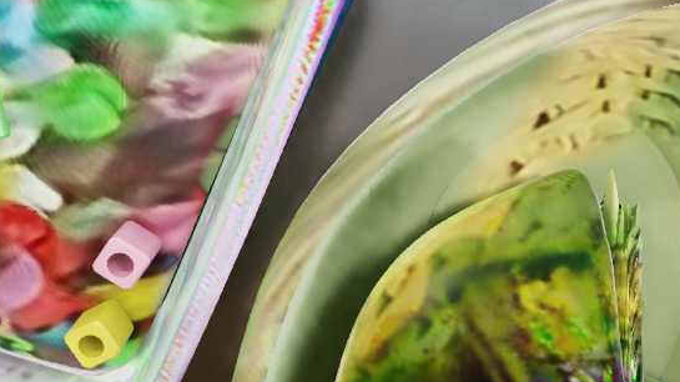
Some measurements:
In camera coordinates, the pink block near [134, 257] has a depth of 14.4 cm.
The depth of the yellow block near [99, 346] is 15.6 cm.
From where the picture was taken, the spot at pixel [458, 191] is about 20.4 cm away.
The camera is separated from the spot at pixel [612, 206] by 16.4 cm.
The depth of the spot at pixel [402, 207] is 20.1 cm.
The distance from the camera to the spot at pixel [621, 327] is 15.9 cm.
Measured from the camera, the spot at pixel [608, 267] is 15.4 cm away.
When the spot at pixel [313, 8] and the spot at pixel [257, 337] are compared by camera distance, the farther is the spot at pixel [257, 337].
